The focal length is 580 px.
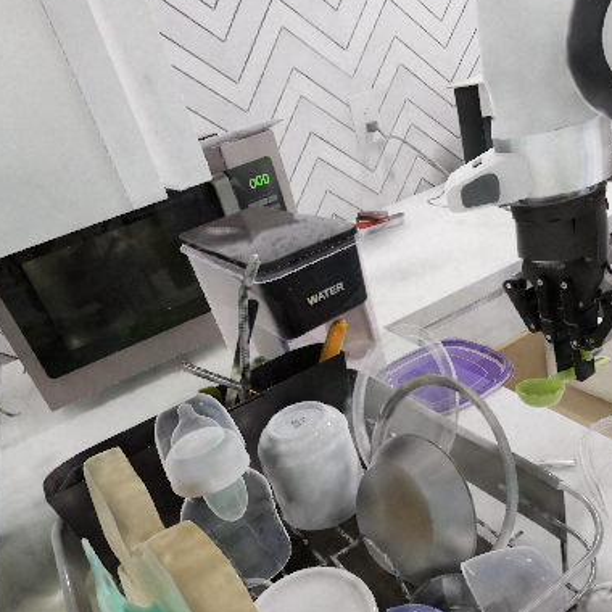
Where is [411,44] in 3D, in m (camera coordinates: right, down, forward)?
(0.292, -0.686, 1.654)

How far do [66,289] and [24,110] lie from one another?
2.392ft

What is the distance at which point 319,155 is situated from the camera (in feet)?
5.292

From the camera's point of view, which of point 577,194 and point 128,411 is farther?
point 128,411

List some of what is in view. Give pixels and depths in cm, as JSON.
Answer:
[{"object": "upturned cup", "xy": [310, 448], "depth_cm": 46.5}]

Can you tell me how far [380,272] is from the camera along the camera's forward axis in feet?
4.053

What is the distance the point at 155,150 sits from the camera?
34.0 centimetres

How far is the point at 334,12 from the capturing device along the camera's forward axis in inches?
61.11

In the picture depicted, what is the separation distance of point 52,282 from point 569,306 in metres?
0.782

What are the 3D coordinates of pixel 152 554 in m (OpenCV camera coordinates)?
(-0.079, 0.130, 0.293)

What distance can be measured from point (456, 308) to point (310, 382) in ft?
1.862

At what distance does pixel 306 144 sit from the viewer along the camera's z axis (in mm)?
1592

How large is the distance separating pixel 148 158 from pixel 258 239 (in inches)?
13.91

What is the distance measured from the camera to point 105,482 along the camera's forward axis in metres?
0.390

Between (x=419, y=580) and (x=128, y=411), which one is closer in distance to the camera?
(x=419, y=580)

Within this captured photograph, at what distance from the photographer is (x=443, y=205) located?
153.5 centimetres

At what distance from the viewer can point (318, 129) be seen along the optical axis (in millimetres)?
1597

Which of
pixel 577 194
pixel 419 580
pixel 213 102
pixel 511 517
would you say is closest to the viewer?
pixel 511 517
